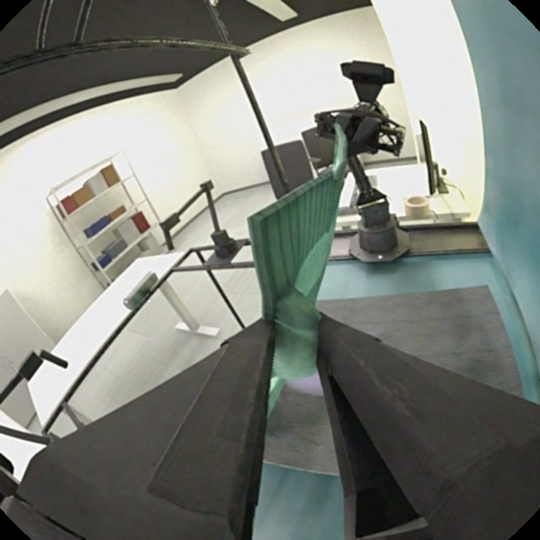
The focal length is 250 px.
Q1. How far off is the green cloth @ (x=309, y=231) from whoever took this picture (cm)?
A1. 10.1 centimetres.

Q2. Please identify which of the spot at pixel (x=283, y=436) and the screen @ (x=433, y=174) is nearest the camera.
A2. The spot at pixel (x=283, y=436).

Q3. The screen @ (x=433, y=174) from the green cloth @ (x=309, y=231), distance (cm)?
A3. 100.2 centimetres.

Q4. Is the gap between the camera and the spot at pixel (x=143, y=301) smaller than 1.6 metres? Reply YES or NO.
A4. YES.

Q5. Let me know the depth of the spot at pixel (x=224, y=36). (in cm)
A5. 56.7 centimetres.

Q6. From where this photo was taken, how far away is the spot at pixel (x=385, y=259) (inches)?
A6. 26.6 inches.

